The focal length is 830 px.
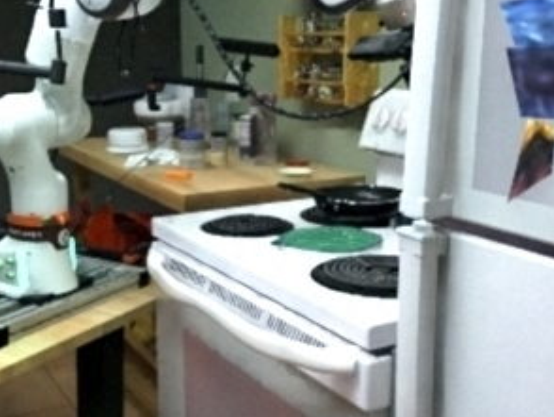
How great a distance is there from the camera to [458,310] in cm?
79.8

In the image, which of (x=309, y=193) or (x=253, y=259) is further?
(x=309, y=193)

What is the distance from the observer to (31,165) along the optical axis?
1556mm

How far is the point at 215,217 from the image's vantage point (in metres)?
1.771

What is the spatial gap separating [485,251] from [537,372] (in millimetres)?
115

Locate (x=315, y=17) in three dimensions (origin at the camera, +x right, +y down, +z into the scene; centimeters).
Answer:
(10.4, -51.8, 230.4)

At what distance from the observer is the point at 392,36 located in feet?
4.207

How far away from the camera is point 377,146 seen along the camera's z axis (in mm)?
1935

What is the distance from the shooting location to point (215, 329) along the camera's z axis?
154.5 centimetres

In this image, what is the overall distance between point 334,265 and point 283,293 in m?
0.120

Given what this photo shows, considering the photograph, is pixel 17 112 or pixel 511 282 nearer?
pixel 511 282

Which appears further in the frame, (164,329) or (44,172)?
(164,329)

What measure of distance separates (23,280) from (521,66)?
116.2cm

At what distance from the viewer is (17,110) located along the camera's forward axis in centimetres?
150.9

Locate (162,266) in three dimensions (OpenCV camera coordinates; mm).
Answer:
(-233, 119, 1689)

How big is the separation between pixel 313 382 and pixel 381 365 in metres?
0.161

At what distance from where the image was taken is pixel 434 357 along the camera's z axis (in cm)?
83.4
